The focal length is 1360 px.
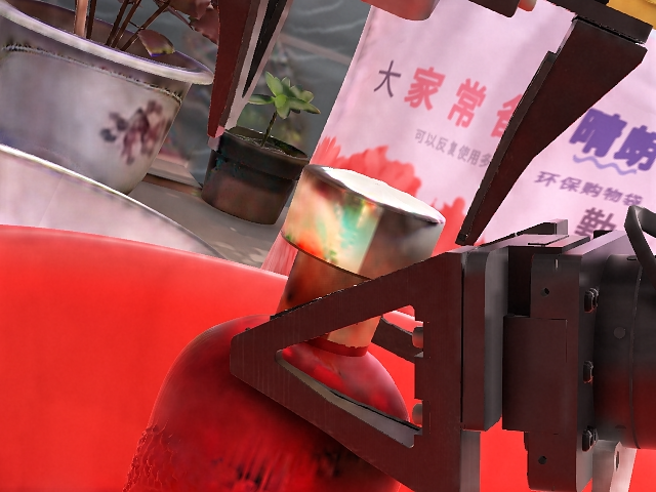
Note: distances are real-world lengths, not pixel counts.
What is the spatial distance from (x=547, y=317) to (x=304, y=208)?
3.33 inches

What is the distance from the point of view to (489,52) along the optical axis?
677 millimetres

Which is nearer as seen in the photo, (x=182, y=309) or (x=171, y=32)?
(x=182, y=309)

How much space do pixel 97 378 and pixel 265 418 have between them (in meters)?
0.16

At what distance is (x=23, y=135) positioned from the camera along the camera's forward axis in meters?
1.27

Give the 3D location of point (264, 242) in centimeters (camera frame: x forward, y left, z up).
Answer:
(145.0, 6.7, 0.4)

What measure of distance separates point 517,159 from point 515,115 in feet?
0.05

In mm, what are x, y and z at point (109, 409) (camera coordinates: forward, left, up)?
(542, 87, -65)

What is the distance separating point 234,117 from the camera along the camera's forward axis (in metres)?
0.42

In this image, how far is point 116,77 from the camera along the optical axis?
1.25 metres

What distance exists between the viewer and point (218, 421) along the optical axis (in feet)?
1.30

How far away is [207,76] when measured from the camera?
131.5 cm

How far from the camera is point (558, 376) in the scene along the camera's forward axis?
14.11 inches

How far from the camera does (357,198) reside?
1.293 ft

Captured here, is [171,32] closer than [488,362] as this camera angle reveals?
No

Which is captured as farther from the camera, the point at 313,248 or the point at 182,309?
the point at 182,309

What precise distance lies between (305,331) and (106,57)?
2.907ft

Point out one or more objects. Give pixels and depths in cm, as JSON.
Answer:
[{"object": "small dark pot", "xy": [236, 183], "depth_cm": 150.5}]
